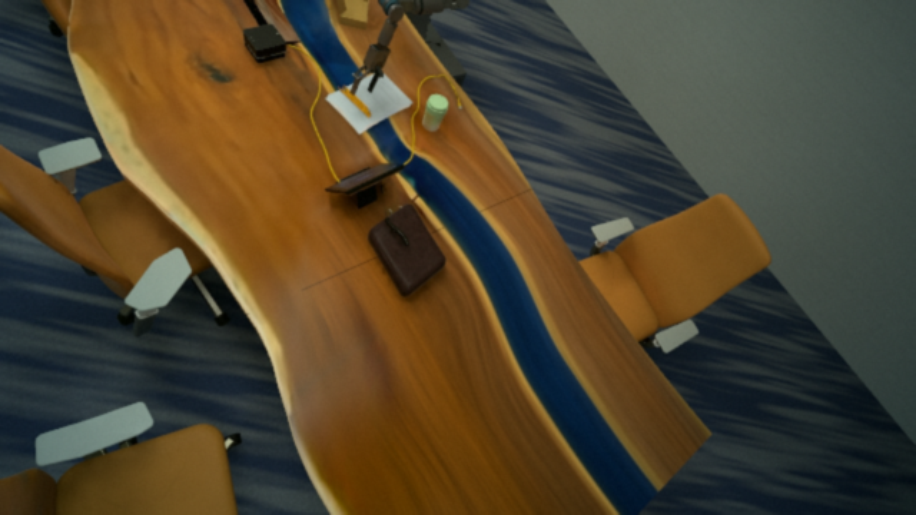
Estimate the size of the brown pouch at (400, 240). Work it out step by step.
Real span ≈ 26.7 cm
Edge pixels: (386, 217), (426, 281)
Apparent span = √((426 - 386)² + (281 - 217)²) = 75 px
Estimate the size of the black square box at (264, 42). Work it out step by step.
Real span ≈ 15.5 cm
Edge pixels: (246, 47), (283, 38)
Apparent span = √((283 - 246)² + (47 - 38)²) = 38 px
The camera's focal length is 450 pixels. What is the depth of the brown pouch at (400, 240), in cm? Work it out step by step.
Depth = focal length × real span / apparent span = 450 × 26.7 / 75 = 160.2 cm
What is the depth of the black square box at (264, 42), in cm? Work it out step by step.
Depth = focal length × real span / apparent span = 450 × 15.5 / 38 = 183.6 cm
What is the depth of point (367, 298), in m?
1.533
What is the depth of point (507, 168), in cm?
198.3
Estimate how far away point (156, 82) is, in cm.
164.8
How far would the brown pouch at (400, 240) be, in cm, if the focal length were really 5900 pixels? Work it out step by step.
Depth = focal length × real span / apparent span = 5900 × 26.7 / 75 = 2100.4 cm
